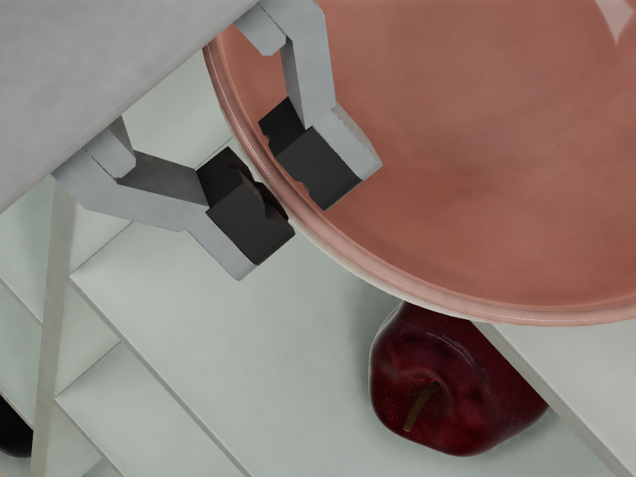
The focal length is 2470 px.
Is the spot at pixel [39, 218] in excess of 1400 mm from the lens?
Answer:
Nope
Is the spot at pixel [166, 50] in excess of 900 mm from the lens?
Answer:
Nope
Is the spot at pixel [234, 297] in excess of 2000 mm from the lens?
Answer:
Nope
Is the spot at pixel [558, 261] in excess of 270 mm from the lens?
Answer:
Yep
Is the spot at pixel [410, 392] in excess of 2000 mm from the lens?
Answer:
Nope
